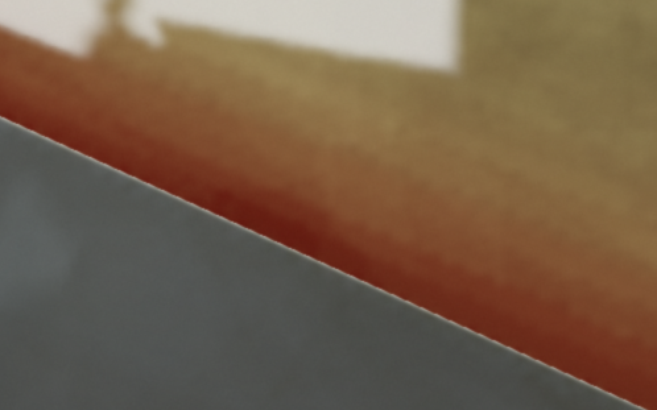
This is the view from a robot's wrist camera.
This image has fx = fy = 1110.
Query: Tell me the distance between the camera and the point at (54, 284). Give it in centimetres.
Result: 12.7cm
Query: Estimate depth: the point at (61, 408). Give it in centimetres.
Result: 11.9cm
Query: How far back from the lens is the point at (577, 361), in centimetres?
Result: 16.2cm
